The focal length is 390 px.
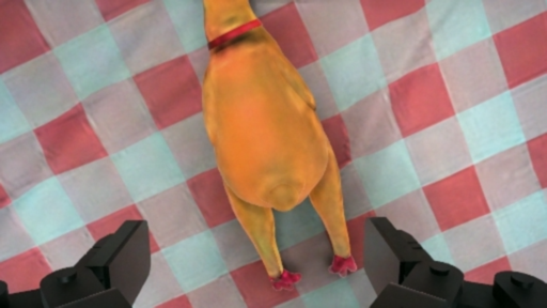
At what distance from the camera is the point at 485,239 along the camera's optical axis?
0.303 m

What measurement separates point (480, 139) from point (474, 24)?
0.267ft

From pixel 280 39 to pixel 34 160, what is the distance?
0.194 metres

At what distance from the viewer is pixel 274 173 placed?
22.1 cm

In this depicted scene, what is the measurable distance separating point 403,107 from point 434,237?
0.105 meters

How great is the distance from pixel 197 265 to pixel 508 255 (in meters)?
0.243

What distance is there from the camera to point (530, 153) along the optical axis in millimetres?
289

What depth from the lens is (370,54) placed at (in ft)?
0.884

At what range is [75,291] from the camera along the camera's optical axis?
3.69 inches

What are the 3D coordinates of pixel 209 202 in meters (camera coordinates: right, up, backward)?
(-0.047, -0.036, -0.289)

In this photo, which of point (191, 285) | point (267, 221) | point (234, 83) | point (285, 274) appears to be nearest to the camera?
point (234, 83)

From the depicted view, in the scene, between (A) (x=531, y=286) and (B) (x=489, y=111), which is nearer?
(A) (x=531, y=286)

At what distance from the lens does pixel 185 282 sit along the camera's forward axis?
0.994ft

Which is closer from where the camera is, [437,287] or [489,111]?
[437,287]

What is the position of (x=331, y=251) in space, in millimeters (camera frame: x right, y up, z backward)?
(45, -75, -301)

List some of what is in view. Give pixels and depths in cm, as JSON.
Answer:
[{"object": "orange rubber chicken", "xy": [293, 153], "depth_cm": 22.0}]

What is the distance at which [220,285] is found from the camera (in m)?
0.304

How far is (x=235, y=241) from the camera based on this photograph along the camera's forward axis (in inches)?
11.68
